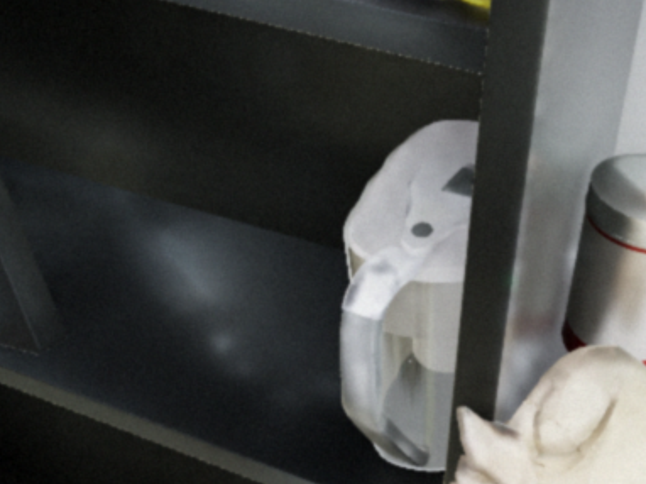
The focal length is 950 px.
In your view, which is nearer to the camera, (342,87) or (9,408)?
(342,87)

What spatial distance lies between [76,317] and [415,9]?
564 millimetres

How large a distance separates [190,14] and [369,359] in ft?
1.536

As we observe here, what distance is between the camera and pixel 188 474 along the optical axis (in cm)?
139.6

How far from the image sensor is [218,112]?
987 mm

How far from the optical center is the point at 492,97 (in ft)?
1.540

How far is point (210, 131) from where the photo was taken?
3.303 feet

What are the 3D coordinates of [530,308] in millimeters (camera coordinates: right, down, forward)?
(135, 43, 613)

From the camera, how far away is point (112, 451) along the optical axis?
4.787 ft

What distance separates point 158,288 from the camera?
3.180 feet

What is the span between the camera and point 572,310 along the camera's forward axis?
703 millimetres

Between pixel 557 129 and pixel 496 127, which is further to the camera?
pixel 557 129

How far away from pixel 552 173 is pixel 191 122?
0.541m

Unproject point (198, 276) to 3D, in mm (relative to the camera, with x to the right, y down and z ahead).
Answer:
(-126, 35, 982)

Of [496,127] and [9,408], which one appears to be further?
[9,408]

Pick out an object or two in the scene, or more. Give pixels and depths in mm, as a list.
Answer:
- crumpled beige bag (628,478): 563 mm

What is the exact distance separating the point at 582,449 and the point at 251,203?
1.790 feet

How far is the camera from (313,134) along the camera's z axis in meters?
0.942
